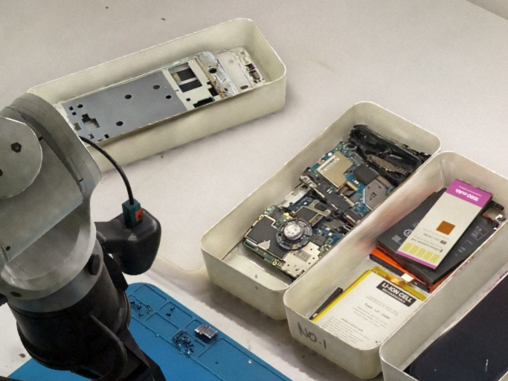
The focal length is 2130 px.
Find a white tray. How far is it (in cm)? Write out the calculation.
Position in the image: (425, 181)
Edges: (362, 221), (439, 288)
Size in the image = sqrt((439 - 362)**2 + (288 - 221)**2) = 102 px
Real size ~ 7.8 cm
Distance from the camera = focal length * real size / size in the image = 2130 * 7.8 / 102 = 162.9 cm
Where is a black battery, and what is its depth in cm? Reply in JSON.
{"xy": [480, 231], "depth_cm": 165.0}
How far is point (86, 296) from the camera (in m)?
1.401
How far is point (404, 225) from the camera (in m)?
1.659
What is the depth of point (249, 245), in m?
1.658
